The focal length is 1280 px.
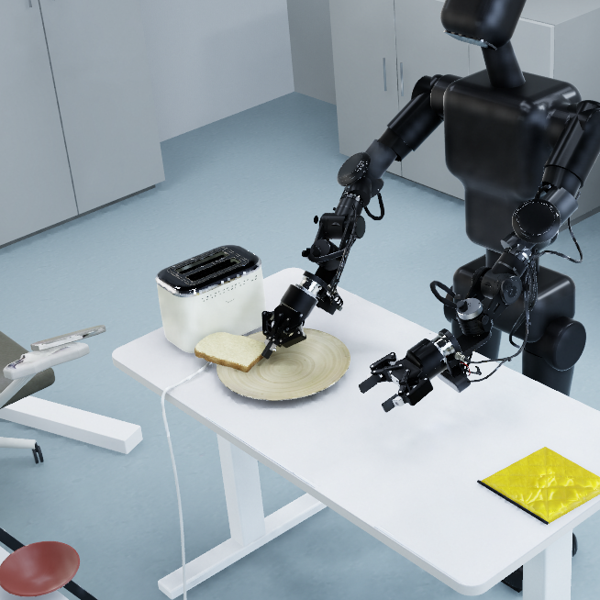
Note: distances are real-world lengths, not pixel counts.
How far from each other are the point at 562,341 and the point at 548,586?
678 mm

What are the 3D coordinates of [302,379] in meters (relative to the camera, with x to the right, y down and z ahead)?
(0.005, 0.177, 2.863)

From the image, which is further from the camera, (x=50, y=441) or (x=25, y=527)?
(x=50, y=441)

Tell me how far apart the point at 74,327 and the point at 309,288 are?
194.8cm

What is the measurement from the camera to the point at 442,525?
240.1cm

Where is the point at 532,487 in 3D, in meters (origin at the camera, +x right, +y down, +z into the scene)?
(0.447, 0.361, 2.467)

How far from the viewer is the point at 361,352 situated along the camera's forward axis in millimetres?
2956

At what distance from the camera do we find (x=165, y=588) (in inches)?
131.64

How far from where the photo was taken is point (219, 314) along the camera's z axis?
2.986 meters

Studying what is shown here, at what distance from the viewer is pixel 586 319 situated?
14.475 ft

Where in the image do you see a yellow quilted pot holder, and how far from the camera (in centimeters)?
[537,494], 244.5 centimeters

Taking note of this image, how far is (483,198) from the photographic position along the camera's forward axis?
9.584ft

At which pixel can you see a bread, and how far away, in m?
(250, 354), 2.926 m

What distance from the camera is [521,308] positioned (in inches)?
116.21

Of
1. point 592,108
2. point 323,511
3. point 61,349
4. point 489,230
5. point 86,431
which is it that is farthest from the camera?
point 86,431

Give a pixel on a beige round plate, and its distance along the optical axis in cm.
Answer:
(323,366), 289.5 cm

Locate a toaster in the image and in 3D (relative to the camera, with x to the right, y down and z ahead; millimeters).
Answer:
(204, 304), at (-220, 10, 2948)

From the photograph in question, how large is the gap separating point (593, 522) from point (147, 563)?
1219 mm

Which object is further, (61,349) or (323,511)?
(323,511)

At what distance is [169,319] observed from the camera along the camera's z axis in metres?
3.006

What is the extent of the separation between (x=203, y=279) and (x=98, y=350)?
1.628 meters
